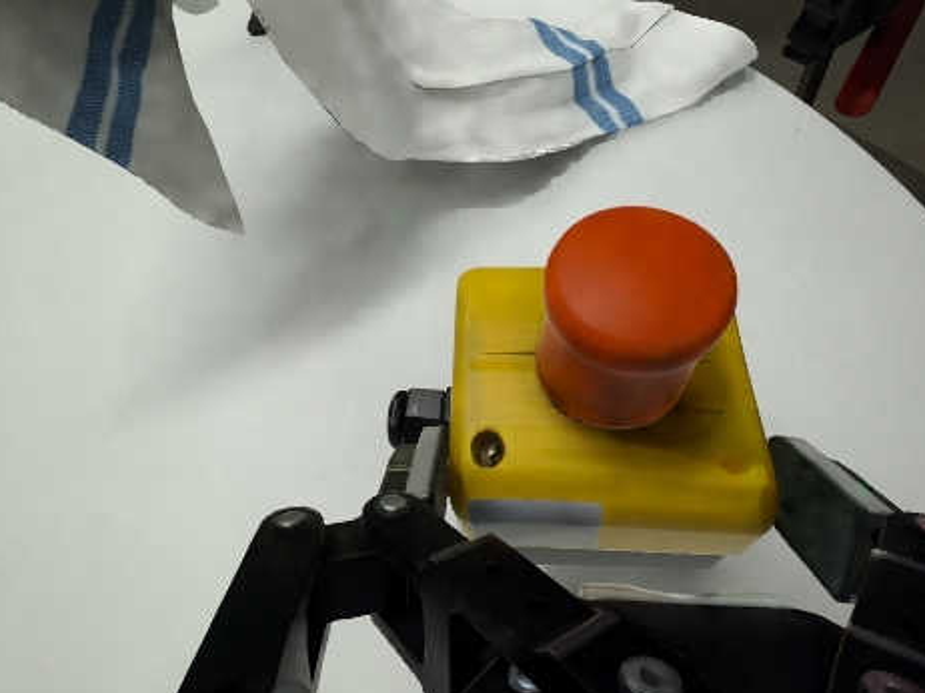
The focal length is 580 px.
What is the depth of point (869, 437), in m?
0.228
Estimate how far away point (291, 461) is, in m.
0.279
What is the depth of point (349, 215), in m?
0.348
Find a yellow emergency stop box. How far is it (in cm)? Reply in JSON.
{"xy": [631, 423], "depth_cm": 13.0}
